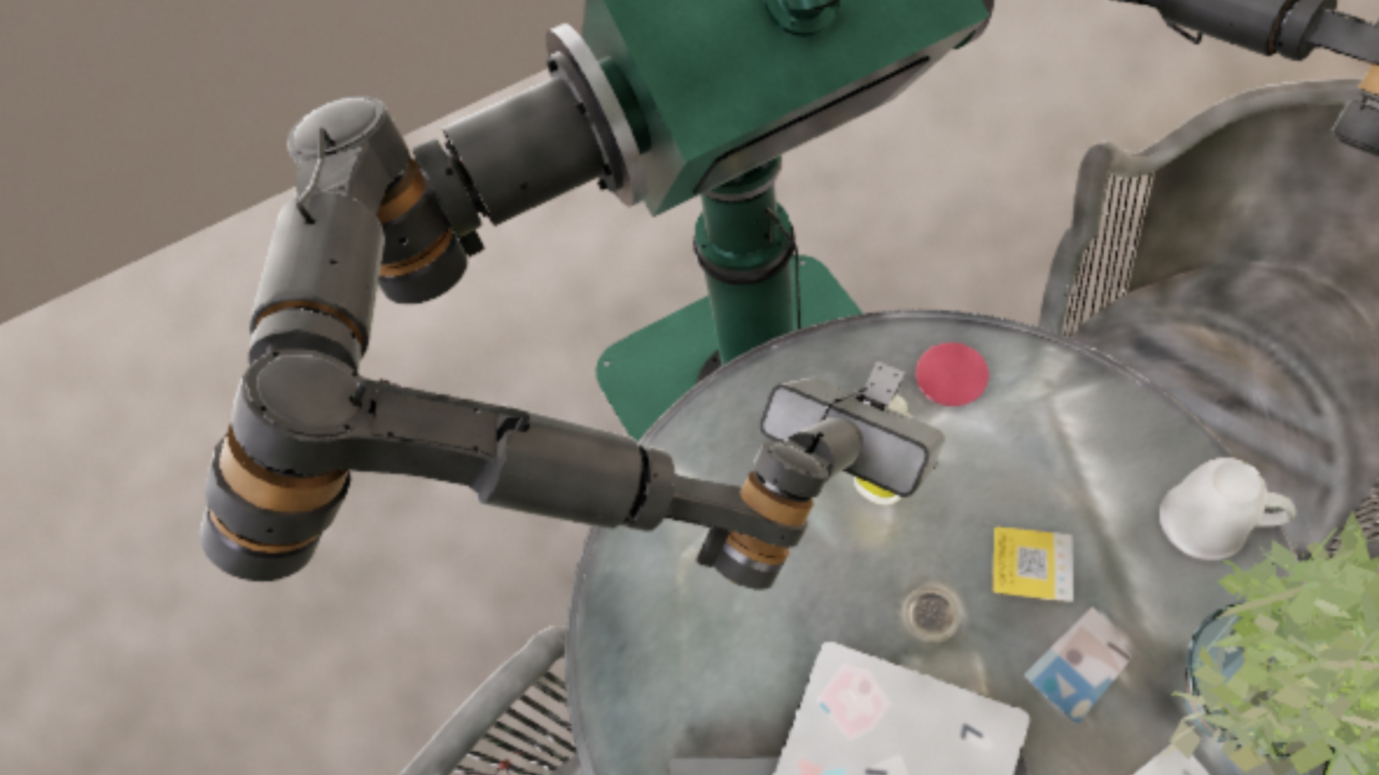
I'd like to know the width of the white mug. [cm] Reply in plain English.
Answer: About 11.8 cm, judging by the image.
What's the straight distance from the green plant at [1263, 687] over to the white mug at [1219, 493] in cm? Reply in plain English.
Answer: roughly 20.4 cm
Give the 3D distance separating the chair at [1247, 274] and the silver laptop at [927, 771]. [cm] Reply in plain English.
Answer: Looks like 107.6 cm.
